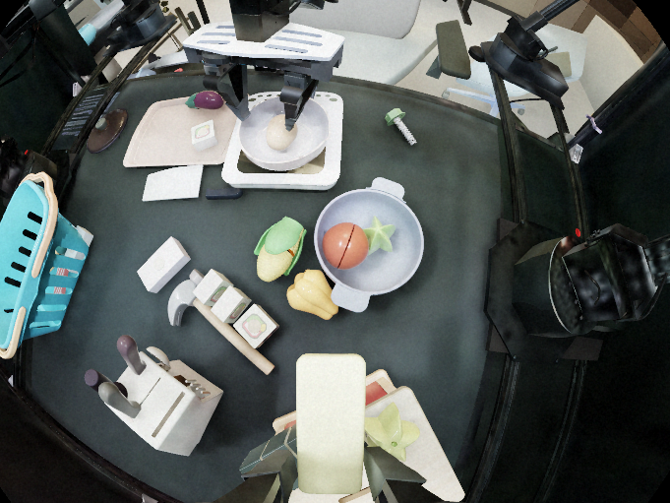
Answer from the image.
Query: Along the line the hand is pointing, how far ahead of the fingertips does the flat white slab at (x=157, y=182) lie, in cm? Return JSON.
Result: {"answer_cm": 23.1}
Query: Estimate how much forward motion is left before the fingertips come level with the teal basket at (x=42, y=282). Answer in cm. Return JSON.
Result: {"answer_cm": 11.5}
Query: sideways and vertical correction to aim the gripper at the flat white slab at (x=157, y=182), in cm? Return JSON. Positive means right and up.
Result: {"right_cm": -26.8, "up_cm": 23.3}
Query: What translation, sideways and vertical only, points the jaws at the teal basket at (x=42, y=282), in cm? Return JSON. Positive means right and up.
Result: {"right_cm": -40.5, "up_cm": 7.5}
